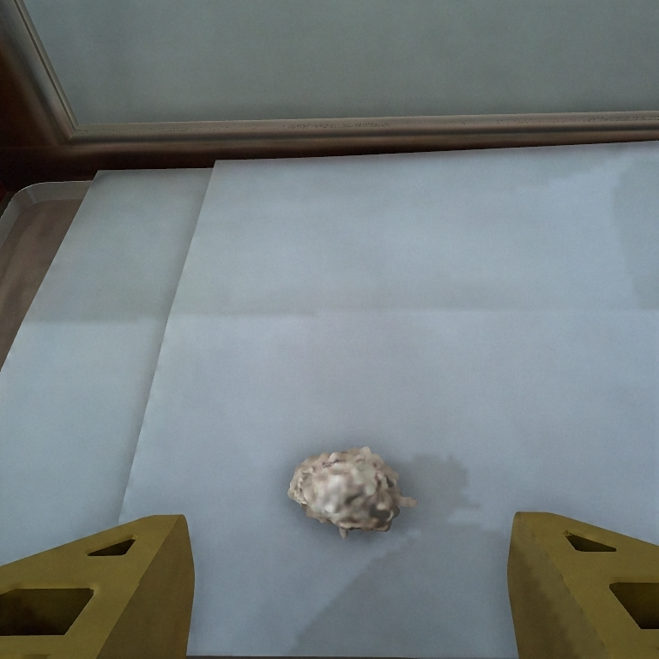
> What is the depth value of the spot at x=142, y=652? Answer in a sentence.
The depth at the spot at x=142, y=652 is 7.0 cm.
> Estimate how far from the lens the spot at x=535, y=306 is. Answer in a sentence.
The range from the camera to the spot at x=535, y=306 is 16.2 cm.
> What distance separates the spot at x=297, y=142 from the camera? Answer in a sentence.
The distance from the camera to the spot at x=297, y=142 comes out to 21.6 cm.
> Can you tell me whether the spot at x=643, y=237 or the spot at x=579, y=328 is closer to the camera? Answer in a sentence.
Comparing how far the spot at x=643, y=237 and the spot at x=579, y=328 are from the camera, the nearer is the spot at x=579, y=328.
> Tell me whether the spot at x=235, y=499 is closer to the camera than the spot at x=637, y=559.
nope
